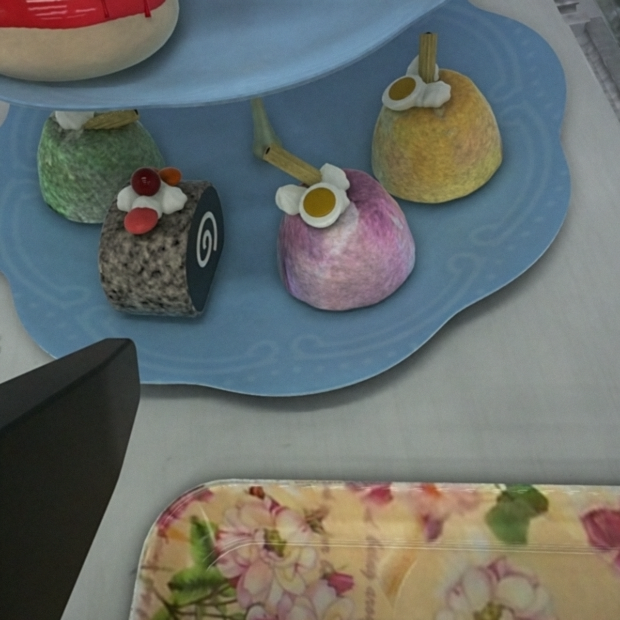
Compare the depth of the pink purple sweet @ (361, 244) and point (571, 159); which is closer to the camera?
pink purple sweet @ (361, 244)
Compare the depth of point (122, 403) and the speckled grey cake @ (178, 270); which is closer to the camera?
point (122, 403)
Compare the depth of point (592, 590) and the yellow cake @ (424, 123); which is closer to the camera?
point (592, 590)
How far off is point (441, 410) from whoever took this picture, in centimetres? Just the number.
25.5
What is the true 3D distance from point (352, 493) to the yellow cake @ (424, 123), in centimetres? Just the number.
14.4
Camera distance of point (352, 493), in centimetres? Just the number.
22.6
